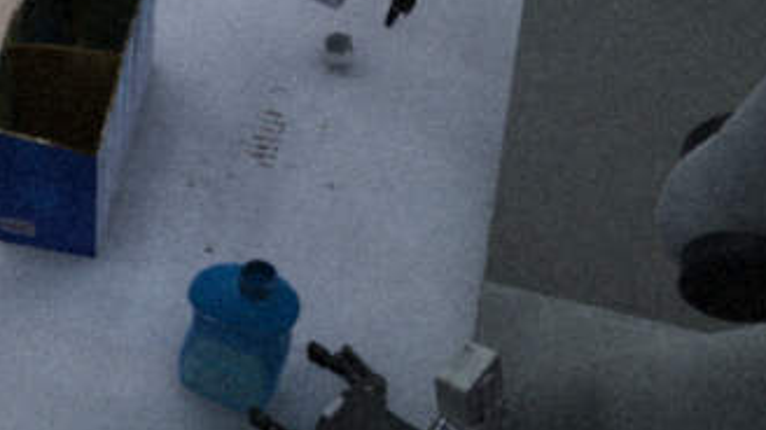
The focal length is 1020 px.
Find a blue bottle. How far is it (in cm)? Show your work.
Pixel: (237, 372)
Edge pixels: (189, 320), (289, 345)
Span in the image = √((289 − 189)² + (345 − 320)²) = 103 px
Actual span ≈ 7.9 cm
Depth = focal length × actual span / span in the image = 1020 × 7.9 / 103 = 78.2 cm
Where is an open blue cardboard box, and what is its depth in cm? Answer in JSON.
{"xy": [57, 52], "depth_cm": 84.1}
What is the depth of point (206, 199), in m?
0.978
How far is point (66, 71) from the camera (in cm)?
86.0
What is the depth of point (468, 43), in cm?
112.4
